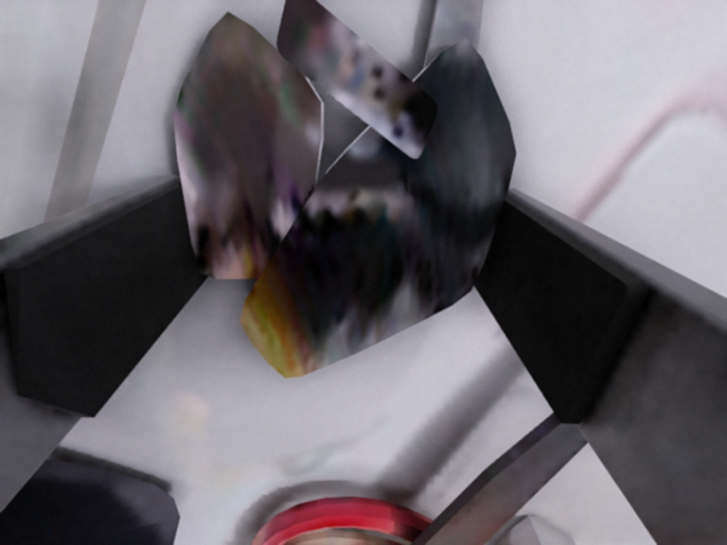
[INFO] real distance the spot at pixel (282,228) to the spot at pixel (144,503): 12.3 cm
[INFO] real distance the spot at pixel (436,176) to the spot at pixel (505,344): 6.7 cm
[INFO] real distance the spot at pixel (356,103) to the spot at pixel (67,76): 5.9 cm
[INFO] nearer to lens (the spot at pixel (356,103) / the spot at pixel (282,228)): the spot at pixel (356,103)
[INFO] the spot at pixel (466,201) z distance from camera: 8.1 cm
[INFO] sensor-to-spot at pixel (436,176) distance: 7.7 cm
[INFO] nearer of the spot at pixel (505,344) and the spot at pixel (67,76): the spot at pixel (67,76)
